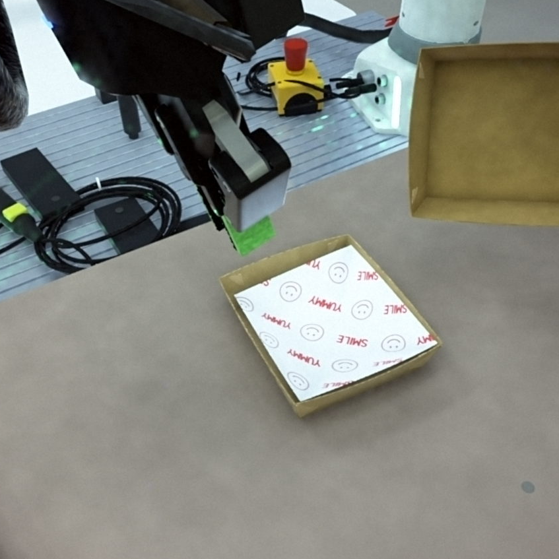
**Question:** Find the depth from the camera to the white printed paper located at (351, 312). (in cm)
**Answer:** The white printed paper located at (351, 312) sits about 55.6 centimetres away.

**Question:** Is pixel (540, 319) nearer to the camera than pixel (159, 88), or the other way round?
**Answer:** Pixel (159, 88) is nearer the lens.

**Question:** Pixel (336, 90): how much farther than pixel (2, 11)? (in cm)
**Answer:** 74.1 centimetres more distance.

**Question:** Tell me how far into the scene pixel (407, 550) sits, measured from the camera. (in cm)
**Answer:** The camera is 41.9 centimetres from pixel (407, 550).

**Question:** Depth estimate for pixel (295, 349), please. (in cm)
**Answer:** Roughly 52.8 centimetres.

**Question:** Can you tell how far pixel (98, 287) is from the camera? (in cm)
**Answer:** Its depth is about 58.7 centimetres.

